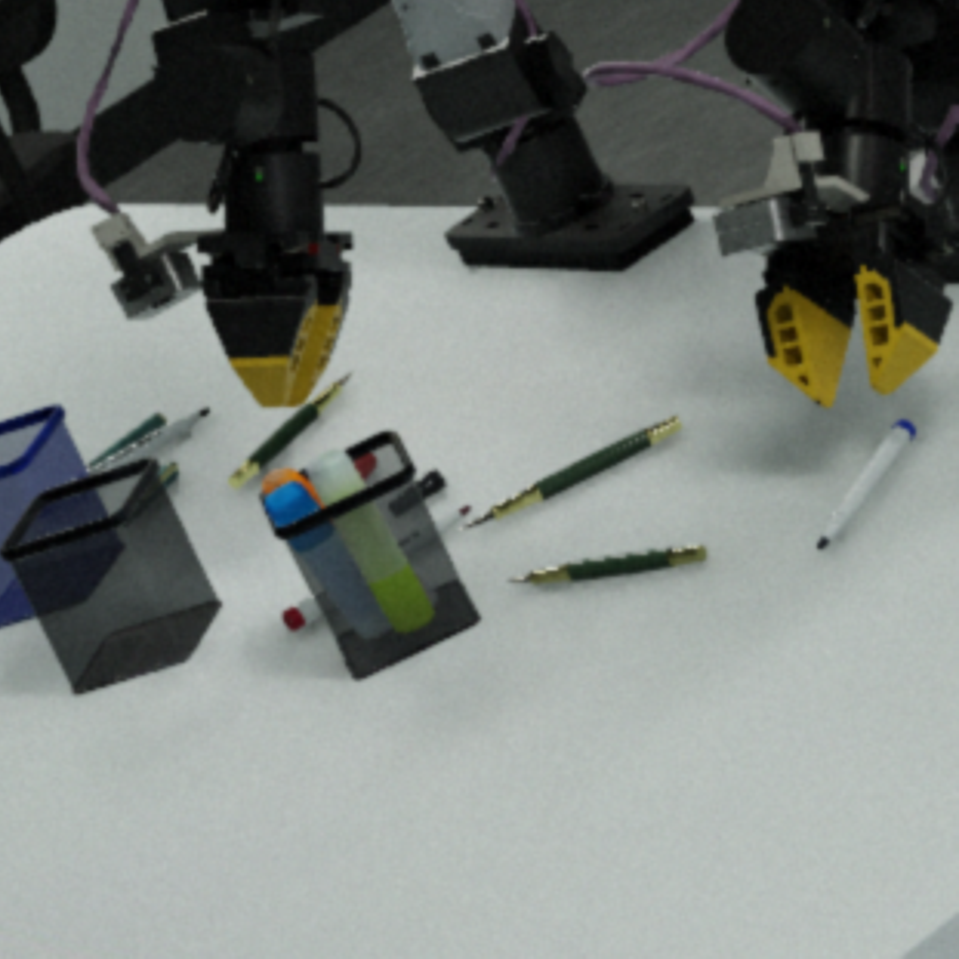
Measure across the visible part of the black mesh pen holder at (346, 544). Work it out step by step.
True size ≈ 7.7 cm
Edge pixels: (308, 588), (434, 525)
Size in the image = √((434 - 308)² + (588 - 525)²) = 141 px
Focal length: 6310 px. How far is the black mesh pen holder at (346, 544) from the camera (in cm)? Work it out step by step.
Distance from the camera = focal length × true size / size in the image = 6310 × 7.7 / 141 = 344.6 cm
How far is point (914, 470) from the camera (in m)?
3.374
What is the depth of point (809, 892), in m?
2.941
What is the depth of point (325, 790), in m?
3.332
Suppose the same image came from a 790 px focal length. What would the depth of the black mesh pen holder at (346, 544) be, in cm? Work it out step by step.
Distance from the camera = focal length × true size / size in the image = 790 × 7.7 / 141 = 43.1 cm
